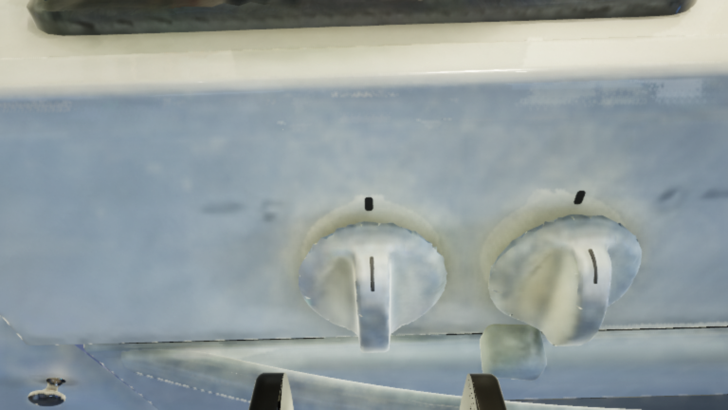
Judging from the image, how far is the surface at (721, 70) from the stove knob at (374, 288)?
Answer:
approximately 0.123 m
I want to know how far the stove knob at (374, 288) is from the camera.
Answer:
approximately 0.140 m
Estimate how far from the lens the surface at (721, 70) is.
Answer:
approximately 0.124 m
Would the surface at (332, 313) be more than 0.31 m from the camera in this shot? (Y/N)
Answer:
N
